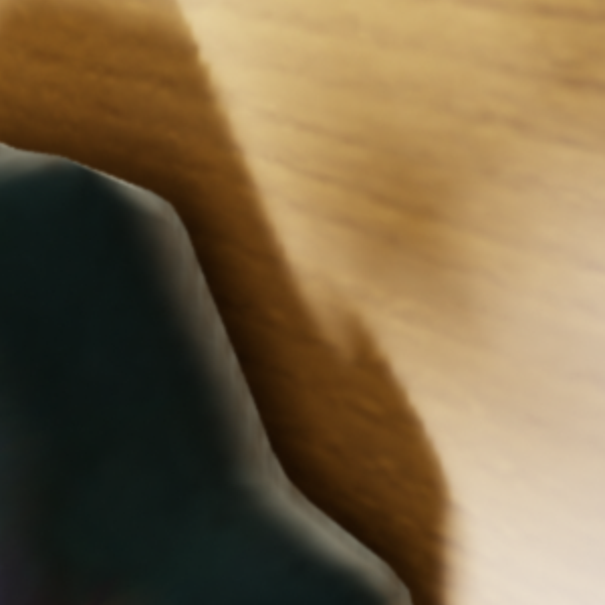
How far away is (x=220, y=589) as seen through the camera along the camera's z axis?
100mm

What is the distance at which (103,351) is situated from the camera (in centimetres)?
10.8

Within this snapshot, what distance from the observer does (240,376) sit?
12.0 cm

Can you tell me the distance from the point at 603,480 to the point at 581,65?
28 mm

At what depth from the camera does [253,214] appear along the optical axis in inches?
4.57

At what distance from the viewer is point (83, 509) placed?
0.104 m

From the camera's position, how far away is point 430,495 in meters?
0.108

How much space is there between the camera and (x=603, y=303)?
0.305ft

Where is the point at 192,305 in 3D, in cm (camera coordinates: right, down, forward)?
(-0.9, 0.0, 11.8)

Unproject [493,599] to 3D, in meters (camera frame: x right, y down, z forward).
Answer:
(0.014, 0.022, 0.105)

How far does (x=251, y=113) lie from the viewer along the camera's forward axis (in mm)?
114

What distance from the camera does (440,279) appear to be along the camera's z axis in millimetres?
103

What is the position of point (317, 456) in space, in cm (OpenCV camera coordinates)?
(0.1, 1.3, 11.6)
